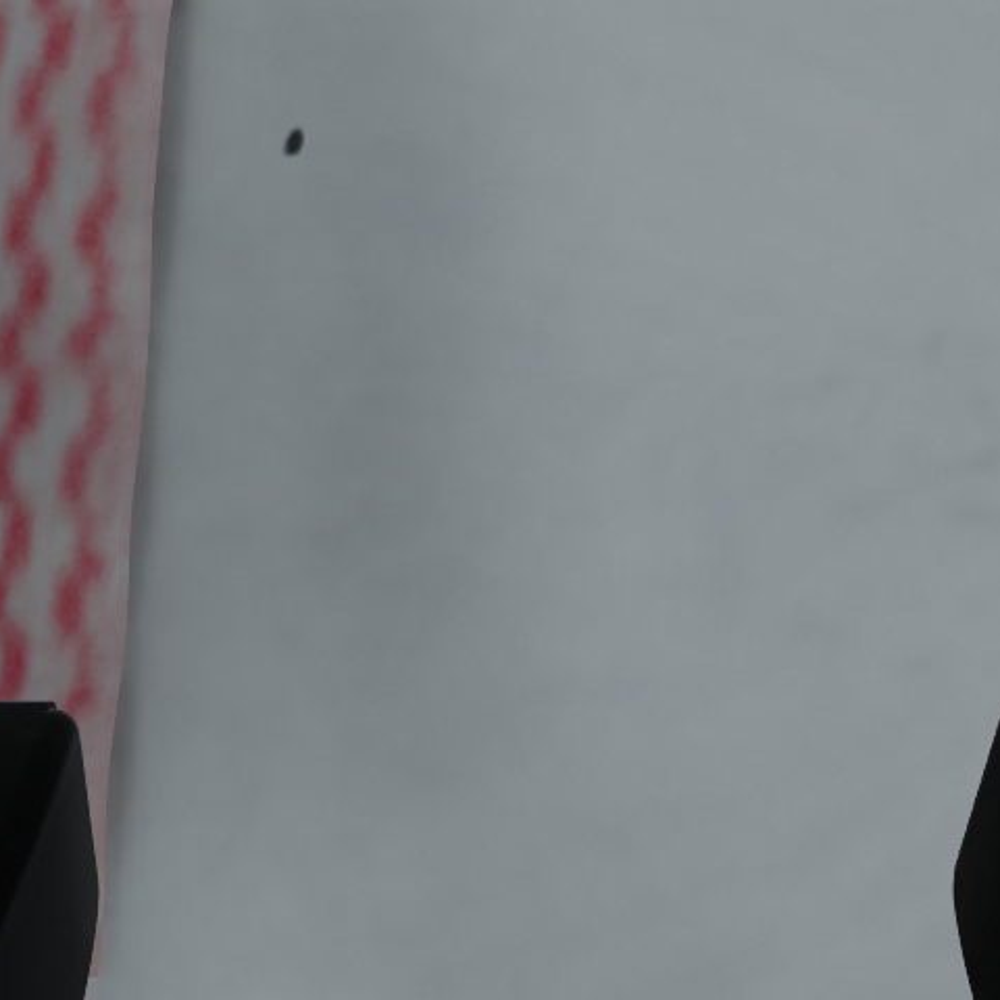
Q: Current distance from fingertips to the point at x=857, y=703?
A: Around 0.165 m, I'd say.
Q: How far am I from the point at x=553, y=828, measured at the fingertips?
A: roughly 0.163 m
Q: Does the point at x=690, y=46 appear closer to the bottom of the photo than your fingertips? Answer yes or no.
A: No.
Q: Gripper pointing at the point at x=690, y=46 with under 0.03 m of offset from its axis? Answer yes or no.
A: No.
